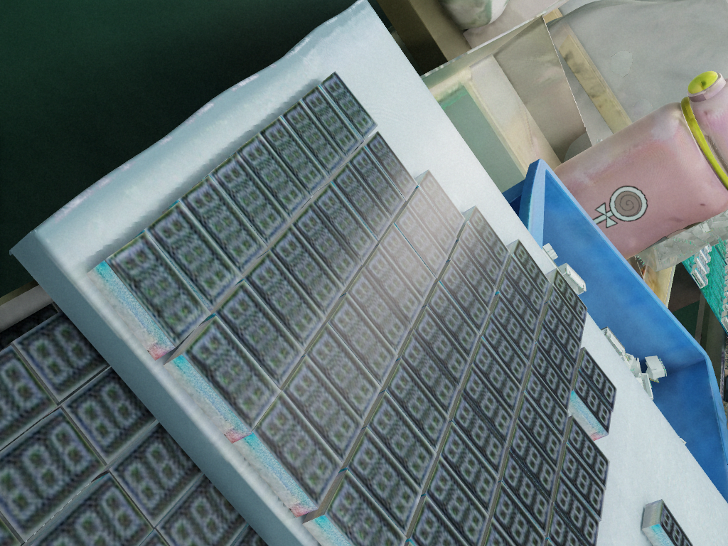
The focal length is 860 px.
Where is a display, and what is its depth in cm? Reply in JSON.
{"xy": [310, 170], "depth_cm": 24.6}
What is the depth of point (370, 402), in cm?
21.8
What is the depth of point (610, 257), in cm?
51.3
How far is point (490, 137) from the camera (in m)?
0.615
